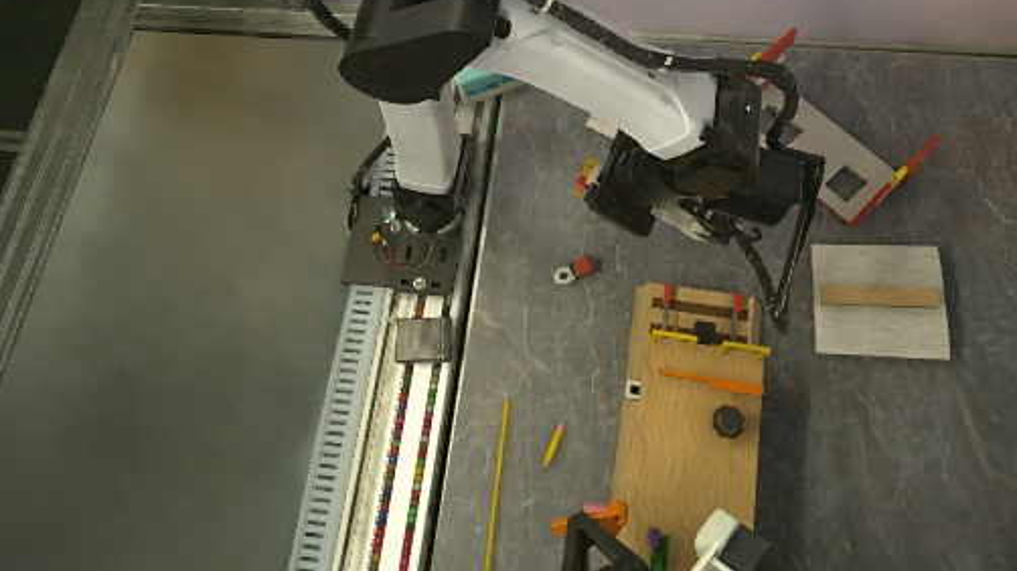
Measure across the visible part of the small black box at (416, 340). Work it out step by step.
True span ≈ 6.3 cm
Endpoints: (395, 340), (453, 340)
Span in the image = 453 - 395 = 58 px
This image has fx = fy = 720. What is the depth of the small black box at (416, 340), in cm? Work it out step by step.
Distance = focal length * true span / span in the image = 720 * 6.3 / 58 = 78.2 cm
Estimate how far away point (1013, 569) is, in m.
0.671
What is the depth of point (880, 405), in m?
0.735
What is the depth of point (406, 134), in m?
0.601
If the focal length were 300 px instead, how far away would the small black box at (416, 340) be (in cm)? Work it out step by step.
Distance = focal length * true span / span in the image = 300 * 6.3 / 58 = 32.6 cm
